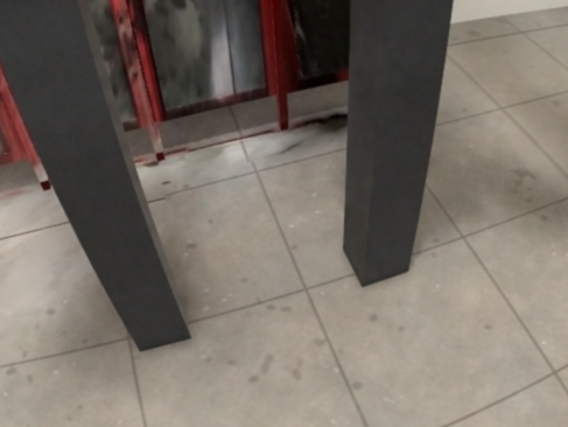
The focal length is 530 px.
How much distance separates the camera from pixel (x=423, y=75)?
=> ~77.9 centimetres
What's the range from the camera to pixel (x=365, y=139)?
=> ~88.9 centimetres
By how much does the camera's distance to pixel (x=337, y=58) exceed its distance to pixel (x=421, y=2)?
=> ~73.9 centimetres
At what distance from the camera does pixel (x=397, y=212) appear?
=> ~100.5 centimetres
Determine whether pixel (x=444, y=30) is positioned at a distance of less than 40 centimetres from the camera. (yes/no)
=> no
